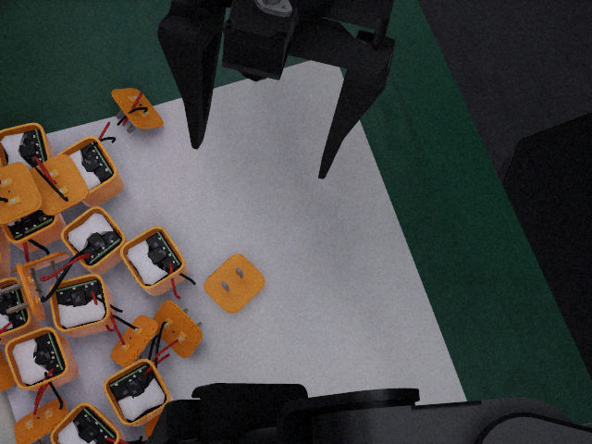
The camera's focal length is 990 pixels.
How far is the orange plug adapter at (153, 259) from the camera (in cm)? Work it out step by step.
True size ~ 4.8 cm
Endpoints: (137, 235), (180, 299)
Apparent size = sqrt((180 - 137)**2 + (299 - 235)**2) = 77 px
Distance = focal length * true size / apparent size = 990 * 4.8 / 77 = 61.7 cm
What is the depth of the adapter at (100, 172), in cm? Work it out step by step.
True size ~ 4.5 cm
Endpoints: (83, 137), (113, 196)
Apparent size = sqrt((113 - 83)**2 + (196 - 137)**2) = 66 px
Distance = focal length * true size / apparent size = 990 * 4.5 / 66 = 67.5 cm
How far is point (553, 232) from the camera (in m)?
1.20
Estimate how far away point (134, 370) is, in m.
0.60
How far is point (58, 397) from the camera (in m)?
0.59
